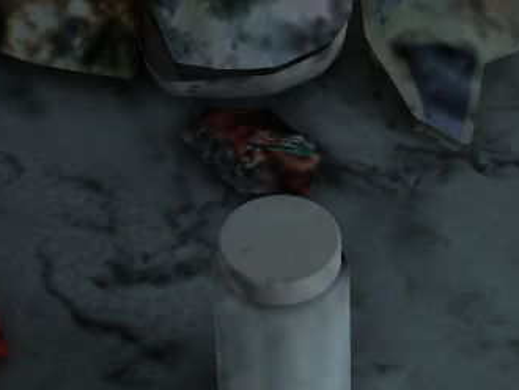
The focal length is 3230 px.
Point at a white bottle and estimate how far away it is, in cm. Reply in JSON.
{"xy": [271, 365], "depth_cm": 124.4}
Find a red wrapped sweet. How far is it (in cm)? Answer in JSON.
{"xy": [280, 161], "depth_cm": 137.2}
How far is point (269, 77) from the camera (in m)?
1.39
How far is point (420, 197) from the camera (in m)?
1.38
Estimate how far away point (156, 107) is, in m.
1.41
